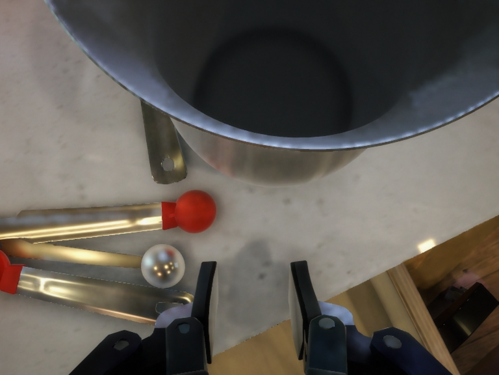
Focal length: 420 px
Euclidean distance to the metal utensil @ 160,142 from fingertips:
0.08 m
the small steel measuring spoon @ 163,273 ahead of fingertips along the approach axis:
0.02 m
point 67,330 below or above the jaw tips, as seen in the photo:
below
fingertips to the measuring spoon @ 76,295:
0.08 m to the left / 0.02 m down / 0.01 m forward
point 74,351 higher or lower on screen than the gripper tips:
lower
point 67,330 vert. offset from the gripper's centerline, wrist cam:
0.04 m down
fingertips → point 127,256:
0.07 m
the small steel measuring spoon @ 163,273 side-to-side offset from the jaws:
0.04 m to the left
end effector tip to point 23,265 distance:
0.11 m
